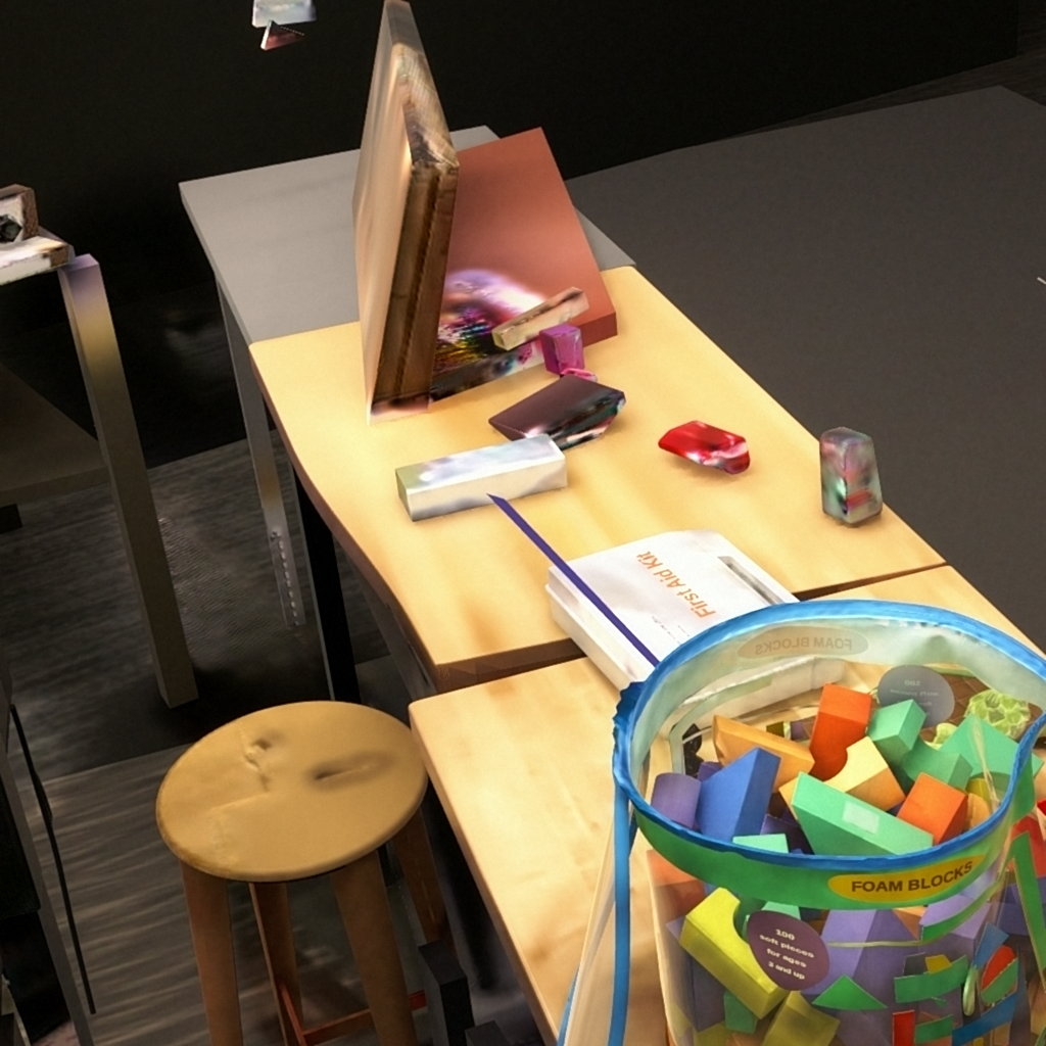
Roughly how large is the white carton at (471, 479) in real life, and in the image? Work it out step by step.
Actual size ≈ 20.0 cm
Opposite edges: (399, 496), (564, 458)
Size in the image = √((564 − 399)² + (496 − 458)²) = 169 px
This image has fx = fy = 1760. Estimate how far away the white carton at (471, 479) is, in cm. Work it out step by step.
Depth = focal length × actual size ÷ size in the image = 1760 × 20.0 ÷ 169 = 208.3 cm
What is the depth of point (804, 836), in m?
1.281
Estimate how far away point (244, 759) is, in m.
2.223
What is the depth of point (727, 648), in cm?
128.5
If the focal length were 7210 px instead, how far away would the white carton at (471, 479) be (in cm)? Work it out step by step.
Depth = focal length × actual size ÷ size in the image = 7210 × 20.0 ÷ 169 = 853.3 cm
